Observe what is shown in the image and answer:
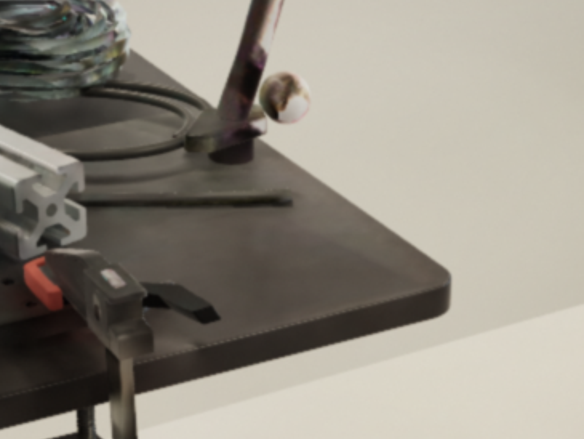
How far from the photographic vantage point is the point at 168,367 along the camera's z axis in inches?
33.98

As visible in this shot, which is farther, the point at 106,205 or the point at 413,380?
the point at 413,380

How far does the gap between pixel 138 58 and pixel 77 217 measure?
0.940ft

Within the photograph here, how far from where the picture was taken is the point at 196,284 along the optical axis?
92.4cm

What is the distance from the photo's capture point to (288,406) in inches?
91.33

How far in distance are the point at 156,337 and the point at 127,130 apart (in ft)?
0.811

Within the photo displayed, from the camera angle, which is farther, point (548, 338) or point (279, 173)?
point (548, 338)

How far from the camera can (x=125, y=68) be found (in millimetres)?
1191

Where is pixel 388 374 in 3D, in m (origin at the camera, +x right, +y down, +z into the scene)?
(0.115, 0.185, 2.391)

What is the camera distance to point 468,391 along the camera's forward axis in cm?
235.3

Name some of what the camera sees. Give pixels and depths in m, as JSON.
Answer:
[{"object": "thin black strip", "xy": [157, 202], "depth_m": 1.001}]

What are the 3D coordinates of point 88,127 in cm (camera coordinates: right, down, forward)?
(-11.2, -5.1, 110.4)

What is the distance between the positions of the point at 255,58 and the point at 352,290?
175 mm

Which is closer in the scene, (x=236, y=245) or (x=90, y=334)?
(x=90, y=334)

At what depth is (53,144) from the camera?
42.52 inches

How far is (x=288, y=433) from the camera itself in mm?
2264

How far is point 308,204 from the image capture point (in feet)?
3.306

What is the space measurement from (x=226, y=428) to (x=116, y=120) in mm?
1197
